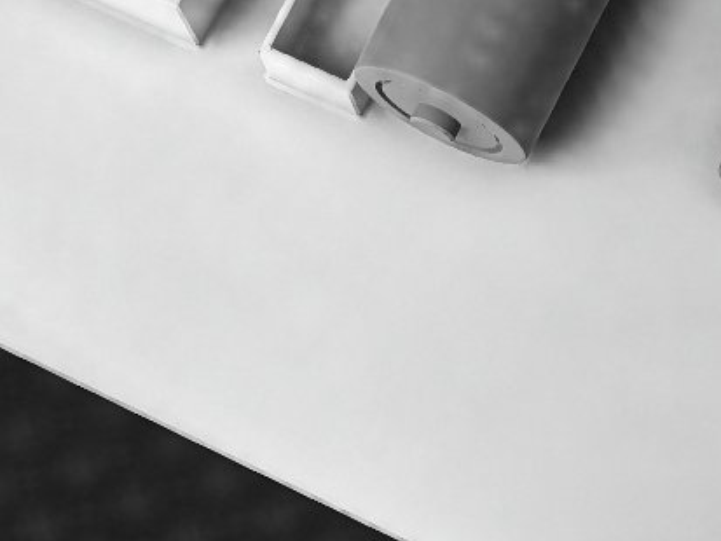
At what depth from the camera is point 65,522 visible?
55.3 centimetres

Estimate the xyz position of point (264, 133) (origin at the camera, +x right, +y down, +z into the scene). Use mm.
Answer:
(-17, -24, 559)

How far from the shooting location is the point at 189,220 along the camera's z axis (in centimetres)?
55.7

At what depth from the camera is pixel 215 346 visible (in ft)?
1.81

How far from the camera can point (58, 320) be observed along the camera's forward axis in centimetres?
55.5

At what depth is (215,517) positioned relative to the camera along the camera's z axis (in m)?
0.55

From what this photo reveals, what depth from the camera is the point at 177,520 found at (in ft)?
1.80

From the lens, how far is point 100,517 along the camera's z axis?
552 millimetres

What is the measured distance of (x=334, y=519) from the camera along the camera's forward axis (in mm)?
546

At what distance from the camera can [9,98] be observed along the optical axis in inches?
22.35
